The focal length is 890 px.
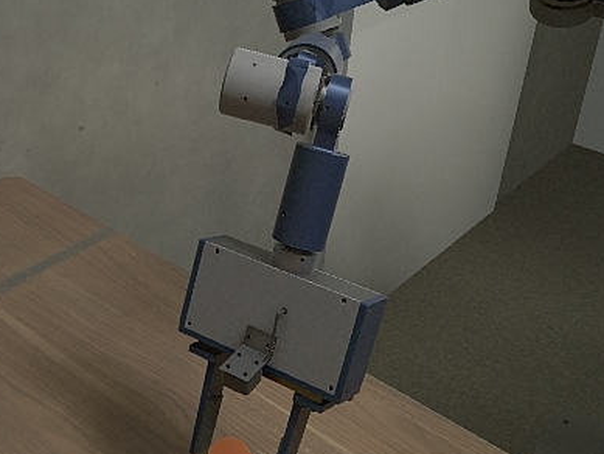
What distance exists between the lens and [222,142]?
1.71 metres

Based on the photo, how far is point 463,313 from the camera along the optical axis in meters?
2.57

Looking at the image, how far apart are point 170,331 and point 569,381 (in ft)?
5.25

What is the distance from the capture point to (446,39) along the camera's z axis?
227.3cm

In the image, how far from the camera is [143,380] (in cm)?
94.7

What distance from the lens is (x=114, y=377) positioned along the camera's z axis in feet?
3.10

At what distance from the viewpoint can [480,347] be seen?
2.45 m

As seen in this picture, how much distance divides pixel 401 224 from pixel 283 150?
68.6 centimetres

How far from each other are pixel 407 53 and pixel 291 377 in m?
1.54

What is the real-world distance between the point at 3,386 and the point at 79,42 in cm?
60.2

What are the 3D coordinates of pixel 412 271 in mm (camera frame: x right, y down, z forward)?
(322, 130, 2691)

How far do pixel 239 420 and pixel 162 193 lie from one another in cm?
77.7

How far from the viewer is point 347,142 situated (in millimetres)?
2055

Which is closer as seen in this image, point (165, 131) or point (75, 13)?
point (75, 13)

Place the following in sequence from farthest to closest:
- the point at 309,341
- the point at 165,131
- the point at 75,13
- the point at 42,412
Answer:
the point at 165,131, the point at 75,13, the point at 42,412, the point at 309,341

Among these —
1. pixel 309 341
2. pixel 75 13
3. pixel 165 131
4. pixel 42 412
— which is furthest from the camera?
pixel 165 131

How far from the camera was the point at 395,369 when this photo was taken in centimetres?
233.7

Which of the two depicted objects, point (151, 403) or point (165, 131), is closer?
point (151, 403)

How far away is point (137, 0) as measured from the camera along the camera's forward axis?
1.38 metres

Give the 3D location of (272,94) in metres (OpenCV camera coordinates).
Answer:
(-0.023, -0.101, 0.673)

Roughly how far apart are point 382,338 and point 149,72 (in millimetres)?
1213

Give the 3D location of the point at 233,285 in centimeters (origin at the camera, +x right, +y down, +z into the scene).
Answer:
(-5.6, 4.7, 72.3)

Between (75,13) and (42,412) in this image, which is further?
(75,13)
